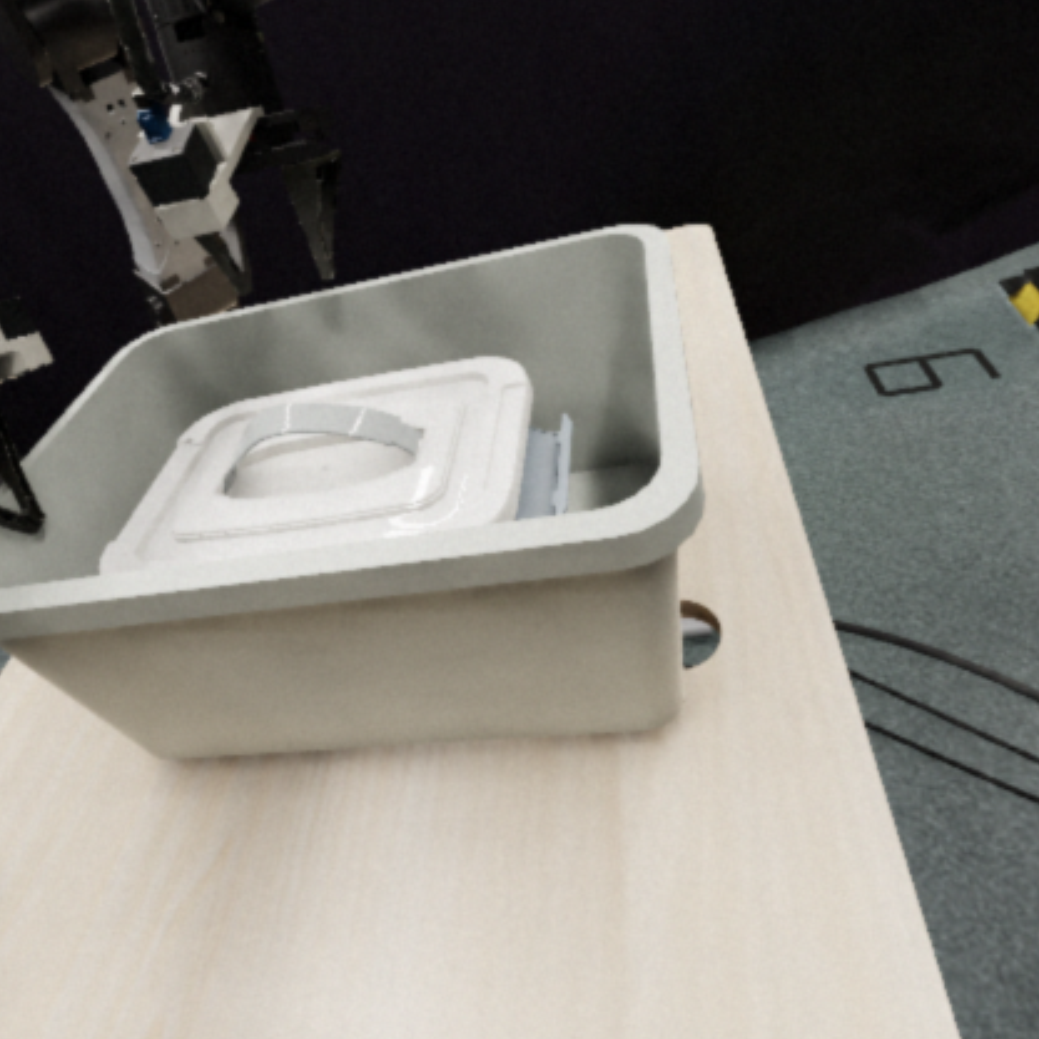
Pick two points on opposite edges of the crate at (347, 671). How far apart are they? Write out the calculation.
Actual size: about 30.3 cm
Opposite edges: (270, 301), (332, 749)
Size in pixels = sqrt((332 - 270)^2 + (749 - 301)^2) = 452 px
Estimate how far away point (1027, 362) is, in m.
1.45
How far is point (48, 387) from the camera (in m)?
2.10
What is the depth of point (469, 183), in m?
1.72
